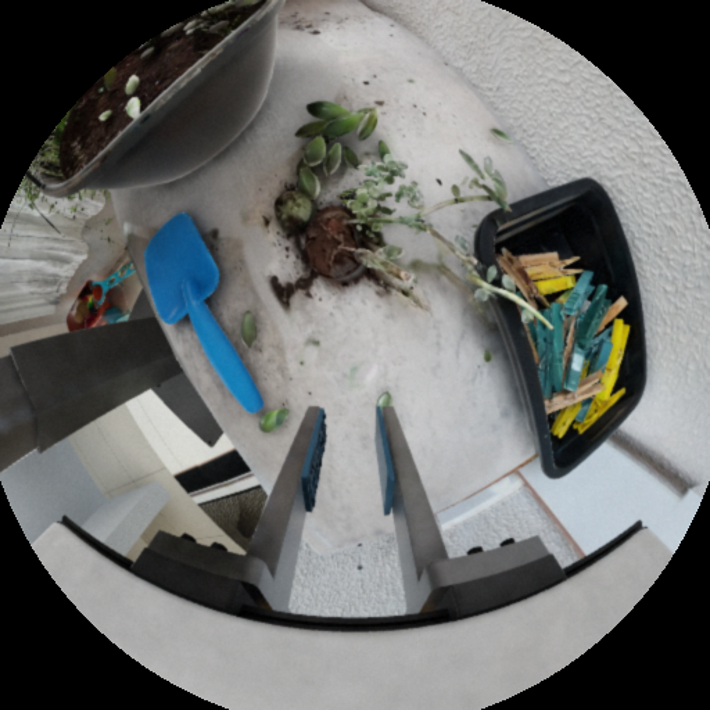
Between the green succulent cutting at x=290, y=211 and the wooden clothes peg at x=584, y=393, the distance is 28 centimeters.
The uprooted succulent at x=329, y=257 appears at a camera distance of 16 centimeters.
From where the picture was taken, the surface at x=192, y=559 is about 3 centimeters away.
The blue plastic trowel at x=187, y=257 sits 18 centimeters from the camera.
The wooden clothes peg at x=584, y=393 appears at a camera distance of 16 centimeters.
